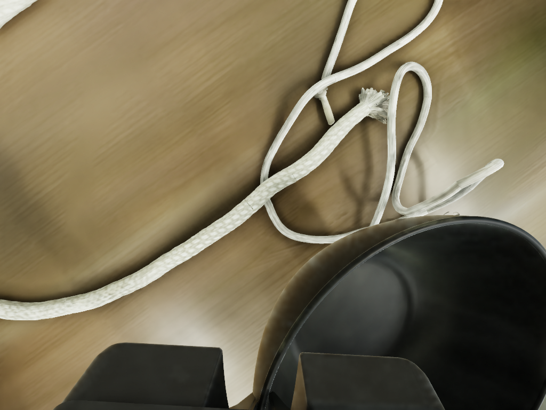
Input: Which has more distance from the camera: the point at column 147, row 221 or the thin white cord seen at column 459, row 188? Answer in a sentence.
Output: Of the thin white cord seen at column 459, row 188 and the point at column 147, row 221, the camera is farther from the point at column 147, row 221.
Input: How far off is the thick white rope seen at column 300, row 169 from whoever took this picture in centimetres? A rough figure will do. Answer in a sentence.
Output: The camera is separated from the thick white rope seen at column 300, row 169 by 23 cm.
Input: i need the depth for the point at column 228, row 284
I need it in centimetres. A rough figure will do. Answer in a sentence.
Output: The distance between the lens and the point at column 228, row 284 is 26 cm.
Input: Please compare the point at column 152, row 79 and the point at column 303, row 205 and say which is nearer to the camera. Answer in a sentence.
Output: Depth-wise, of the point at column 152, row 79 and the point at column 303, row 205, the nearer is the point at column 152, row 79.
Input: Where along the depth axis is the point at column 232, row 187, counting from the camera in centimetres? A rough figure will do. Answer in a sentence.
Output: Relative to the camera, the point at column 232, row 187 sits at a depth of 24 cm.
